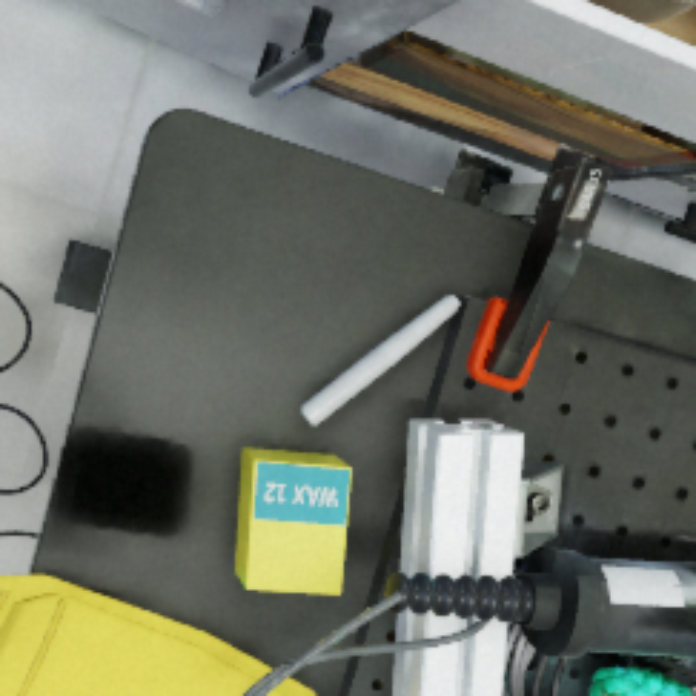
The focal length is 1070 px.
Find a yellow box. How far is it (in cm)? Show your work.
Pixel: (287, 505)
Opposite edges: (285, 592), (297, 452)
Span in pixels = √((297 − 285)² + (592 − 452)²) = 141 px
Real span ≈ 6.3 cm
Depth = focal length × real span / span in pixels = 1070 × 6.3 / 141 = 47.8 cm
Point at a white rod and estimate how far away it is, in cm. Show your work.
Pixel: (399, 342)
Opposite edges: (306, 417), (458, 298)
Span in pixels = √((458 − 306)² + (417 − 298)²) = 193 px
Real span ≈ 8.9 cm
Depth = focal length × real span / span in pixels = 1070 × 8.9 / 193 = 49.3 cm
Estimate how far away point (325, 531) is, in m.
0.48
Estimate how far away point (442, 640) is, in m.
0.47
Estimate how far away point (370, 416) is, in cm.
50.5
